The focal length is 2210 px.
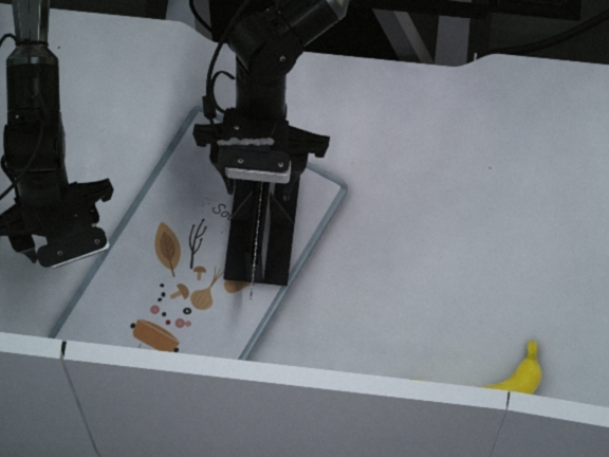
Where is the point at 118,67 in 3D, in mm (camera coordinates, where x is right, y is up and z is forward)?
(-237, 206, 2823)

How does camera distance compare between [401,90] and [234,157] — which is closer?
[234,157]

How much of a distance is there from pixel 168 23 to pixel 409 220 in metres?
0.41

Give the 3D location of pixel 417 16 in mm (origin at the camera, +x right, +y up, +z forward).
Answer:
(171, 323, 3360)

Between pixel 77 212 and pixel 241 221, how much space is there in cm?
30.8

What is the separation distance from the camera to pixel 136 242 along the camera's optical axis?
8.968 feet

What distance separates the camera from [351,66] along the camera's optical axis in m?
2.82

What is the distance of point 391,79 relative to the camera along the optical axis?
2.82 meters

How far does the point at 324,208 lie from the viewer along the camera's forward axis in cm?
274.8

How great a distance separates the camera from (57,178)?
244.8cm

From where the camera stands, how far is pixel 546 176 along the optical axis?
277.6 cm

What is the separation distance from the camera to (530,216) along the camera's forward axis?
2758mm

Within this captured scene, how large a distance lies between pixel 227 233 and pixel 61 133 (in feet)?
1.28

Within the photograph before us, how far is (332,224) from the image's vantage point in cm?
275.4

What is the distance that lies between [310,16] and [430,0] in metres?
0.48

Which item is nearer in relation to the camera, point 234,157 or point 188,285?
point 234,157

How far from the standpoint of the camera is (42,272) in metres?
2.73

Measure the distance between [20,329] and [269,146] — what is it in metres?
0.45

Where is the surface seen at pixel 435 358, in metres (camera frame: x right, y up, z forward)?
(0.160, -0.158, 2.698)

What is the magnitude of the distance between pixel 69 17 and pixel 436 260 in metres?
0.57
